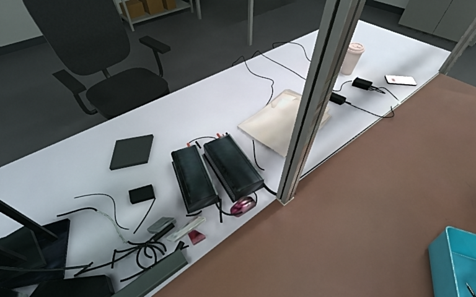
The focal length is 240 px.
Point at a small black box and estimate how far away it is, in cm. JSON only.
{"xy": [136, 193], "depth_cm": 79.8}
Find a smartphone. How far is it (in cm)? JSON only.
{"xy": [405, 80], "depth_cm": 123.0}
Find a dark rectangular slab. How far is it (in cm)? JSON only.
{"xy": [141, 154], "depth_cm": 91.3}
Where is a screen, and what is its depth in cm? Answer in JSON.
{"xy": [57, 243], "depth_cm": 69.5}
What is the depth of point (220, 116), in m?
1.074
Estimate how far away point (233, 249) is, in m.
0.692
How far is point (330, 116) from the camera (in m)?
1.054
